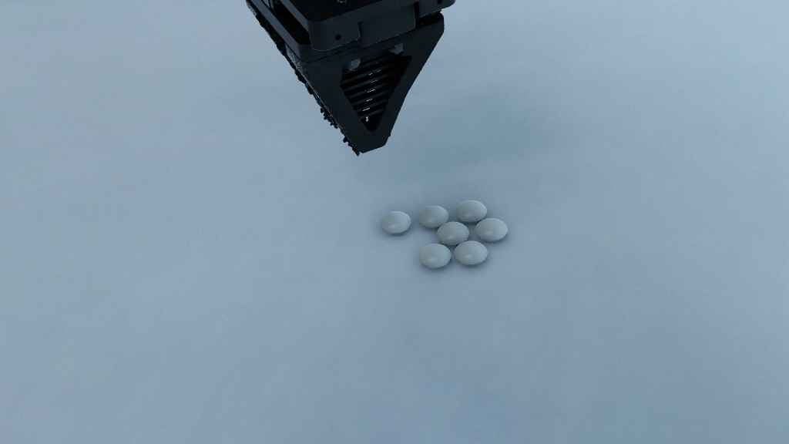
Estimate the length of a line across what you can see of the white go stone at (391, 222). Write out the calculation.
Actual size ~ 1.7 cm
Edge pixels: (380, 222), (410, 222)
Size in pixels = 410 - 380 = 30 px
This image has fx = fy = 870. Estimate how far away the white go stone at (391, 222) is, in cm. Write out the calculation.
Distance from the camera = focal length * actual size / size in pixels = 870 * 1.7 / 30 = 49.3 cm
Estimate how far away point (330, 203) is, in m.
0.49
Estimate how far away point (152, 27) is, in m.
0.65
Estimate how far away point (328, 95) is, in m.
0.38
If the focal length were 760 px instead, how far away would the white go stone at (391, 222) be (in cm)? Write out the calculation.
Distance from the camera = focal length * actual size / size in pixels = 760 * 1.7 / 30 = 43.1 cm
